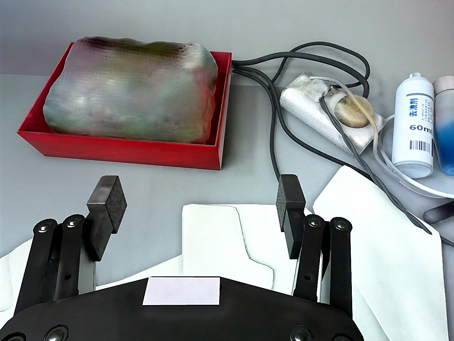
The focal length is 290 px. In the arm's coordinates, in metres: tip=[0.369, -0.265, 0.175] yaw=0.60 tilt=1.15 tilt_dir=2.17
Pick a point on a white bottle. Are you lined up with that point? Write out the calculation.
White bottle: at (420, 135)
Going straight down, the gripper lands at: (213, 262)
Error right in the image ≈ 0.221 m
Error up in the image ≈ 0.127 m
Image right, in the arm's axes = (cos(yaw), sin(yaw)) = (cos(0.60), sin(0.60)) = (0.825, 0.565)
Image up, in the arm's axes = (-sin(yaw), cos(yaw)) = (-0.565, 0.825)
Move = error right × image right + error up × image up = 0.221 × (0.825, 0.565) + 0.127 × (-0.565, 0.825) = (0.111, 0.230) m
Goal = tip + move = (0.369, -0.265) + (0.111, 0.230) = (0.480, -0.035) m
Distance to move = √(0.111² + 0.230²) = 0.255 m
Lined up (within 0.02 m)? 0.255 ≥ 0.02, so no
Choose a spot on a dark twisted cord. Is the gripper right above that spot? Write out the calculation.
Dark twisted cord: at (415, 222)
Going straight down, the gripper lands at: (213, 262)
Error right in the image ≈ 0.210 m
Error up in the image ≈ 0.042 m
Image right, in the arm's axes = (cos(yaw), sin(yaw)) = (cos(0.60), sin(0.60)) = (0.825, 0.565)
Image up, in the arm's axes = (-sin(yaw), cos(yaw)) = (-0.565, 0.825)
Move = error right × image right + error up × image up = 0.210 × (0.825, 0.565) + 0.042 × (-0.565, 0.825) = (0.150, 0.153) m
Goal = tip + move = (0.369, -0.265) + (0.150, 0.153) = (0.519, -0.112) m
Distance to move = √(0.150² + 0.153²) = 0.214 m
Lined up (within 0.02 m)? 0.214 ≥ 0.02, so no
